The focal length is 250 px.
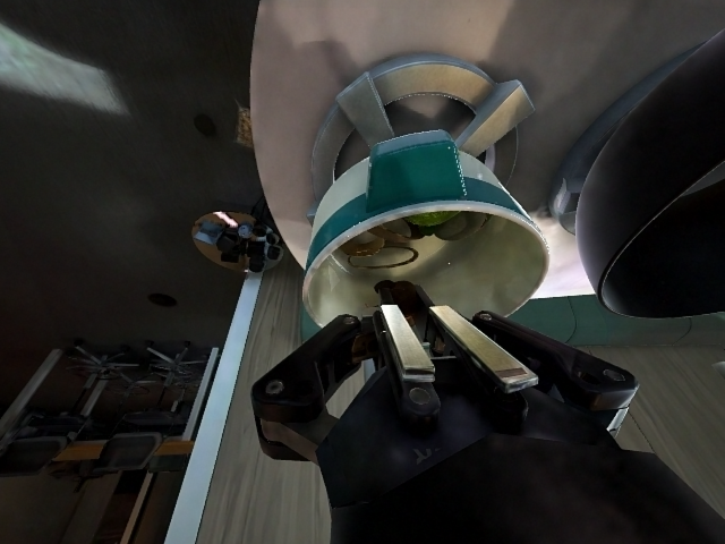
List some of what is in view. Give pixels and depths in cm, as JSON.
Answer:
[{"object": "brown ring", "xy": [376, 244], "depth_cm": 17.1}]

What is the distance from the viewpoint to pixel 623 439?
1.228 meters

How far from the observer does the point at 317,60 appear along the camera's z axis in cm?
12.2

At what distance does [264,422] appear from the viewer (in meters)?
0.080

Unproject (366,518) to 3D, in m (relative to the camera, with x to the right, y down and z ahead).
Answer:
(0.001, 0.043, 0.043)

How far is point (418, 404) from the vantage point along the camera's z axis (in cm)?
7.0

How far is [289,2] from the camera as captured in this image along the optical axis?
107 millimetres

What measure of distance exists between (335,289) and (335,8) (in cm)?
14.6

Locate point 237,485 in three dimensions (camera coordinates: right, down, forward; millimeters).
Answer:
(-487, 831, 969)

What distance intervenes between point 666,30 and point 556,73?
47mm

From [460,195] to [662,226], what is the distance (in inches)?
7.32

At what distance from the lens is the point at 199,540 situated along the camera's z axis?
2.856ft

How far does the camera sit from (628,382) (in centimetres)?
8.3

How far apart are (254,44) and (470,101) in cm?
10.8

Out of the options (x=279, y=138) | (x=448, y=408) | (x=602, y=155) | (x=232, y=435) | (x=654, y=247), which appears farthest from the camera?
(x=232, y=435)

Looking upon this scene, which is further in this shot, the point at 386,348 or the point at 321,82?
the point at 321,82

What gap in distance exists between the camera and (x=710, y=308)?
0.498 ft
